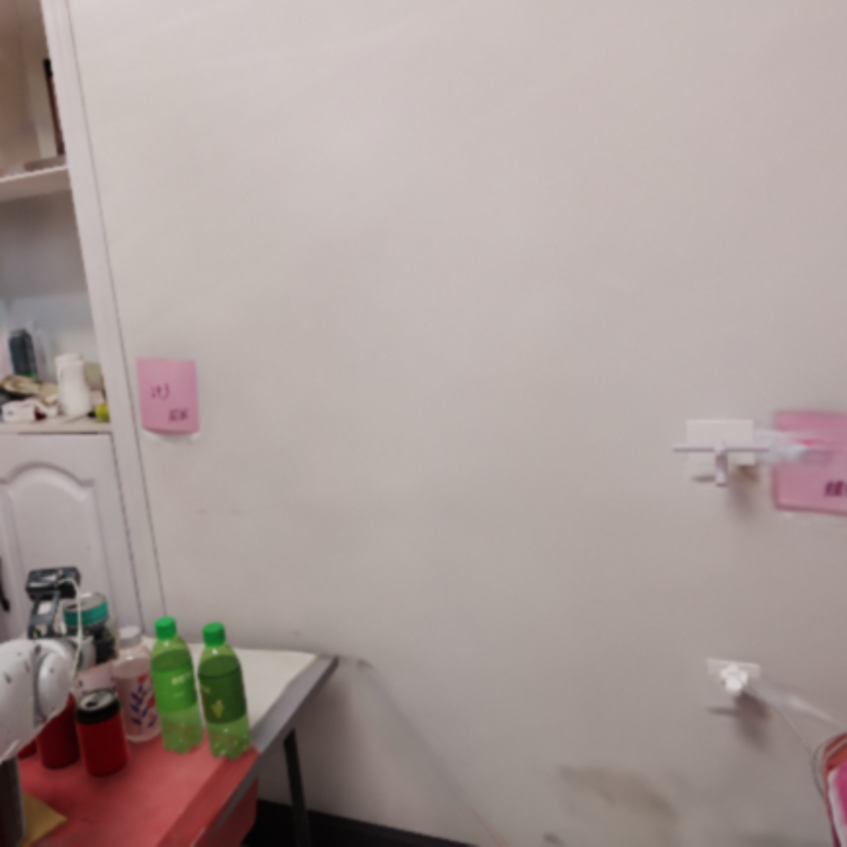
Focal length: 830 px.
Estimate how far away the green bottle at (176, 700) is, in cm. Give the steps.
Real size ≈ 18.1 cm
Edge pixels: (166, 638), (186, 752)
Size in pixels = √((186 - 166)² + (752 - 638)²) = 116 px
Distance from the camera = focal length · real size / size in pixels = 830 · 18.1 / 116 = 129.5 cm
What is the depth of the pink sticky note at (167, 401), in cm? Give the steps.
Real size ≈ 14.9 cm
Edge pixels: (165, 360), (170, 435)
Size in pixels = √((170 - 165)² + (435 - 360)²) = 75 px
Distance from the camera = focal length · real size / size in pixels = 830 · 14.9 / 75 = 164.9 cm
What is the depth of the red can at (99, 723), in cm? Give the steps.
Real size ≈ 12.3 cm
Edge pixels: (94, 690), (108, 776)
Size in pixels = √((108 - 94)² + (776 - 690)²) = 87 px
Distance from the camera = focal length · real size / size in pixels = 830 · 12.3 / 87 = 117.3 cm
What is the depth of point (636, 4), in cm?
115.8
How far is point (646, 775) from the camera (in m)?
1.369
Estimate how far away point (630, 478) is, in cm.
128.7
